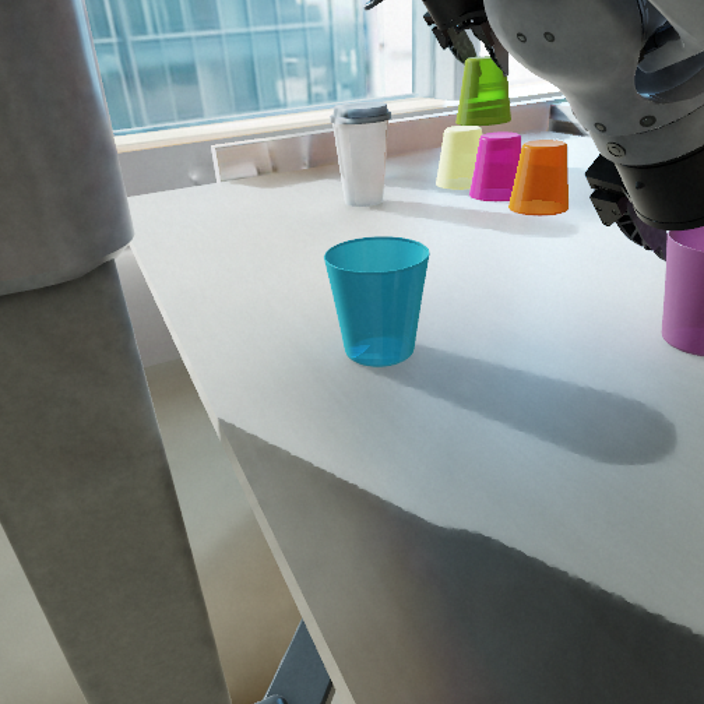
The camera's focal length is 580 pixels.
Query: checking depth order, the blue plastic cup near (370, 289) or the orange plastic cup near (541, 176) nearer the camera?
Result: The blue plastic cup.
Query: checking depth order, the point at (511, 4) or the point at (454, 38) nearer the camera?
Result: The point at (511, 4).
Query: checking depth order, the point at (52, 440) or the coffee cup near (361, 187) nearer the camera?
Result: The point at (52, 440).
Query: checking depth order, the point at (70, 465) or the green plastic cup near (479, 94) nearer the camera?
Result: The point at (70, 465).
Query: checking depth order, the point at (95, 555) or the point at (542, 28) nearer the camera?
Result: The point at (542, 28).
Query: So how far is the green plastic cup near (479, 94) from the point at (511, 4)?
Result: 59.0 cm.
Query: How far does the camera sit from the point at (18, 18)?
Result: 22.5 cm.
